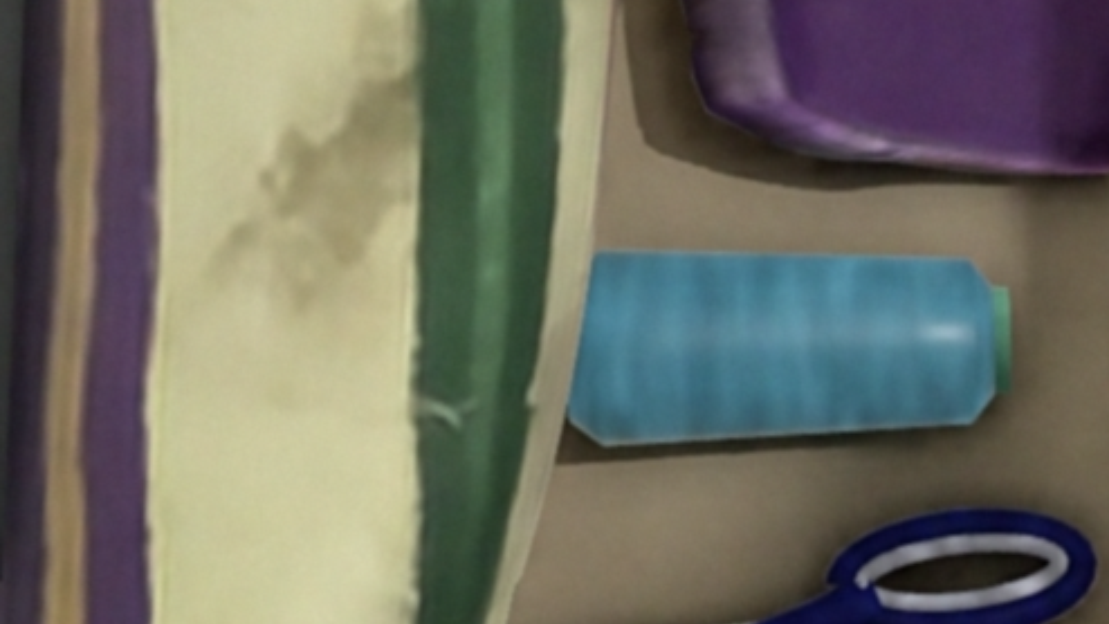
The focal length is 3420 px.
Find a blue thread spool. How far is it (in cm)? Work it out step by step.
Position in the image: (746, 328)
Edge pixels: (786, 253), (786, 435)
Apparent size = 435 - 253 = 182 px
Real size: about 4.8 cm
Distance = focal length * real size / apparent size = 3420 * 4.8 / 182 = 90.2 cm
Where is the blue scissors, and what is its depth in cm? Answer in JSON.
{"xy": [822, 622], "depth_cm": 89.5}
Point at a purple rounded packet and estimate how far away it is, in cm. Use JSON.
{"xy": [887, 41], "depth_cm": 91.8}
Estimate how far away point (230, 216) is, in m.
0.647
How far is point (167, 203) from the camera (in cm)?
64.9
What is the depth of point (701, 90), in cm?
91.2
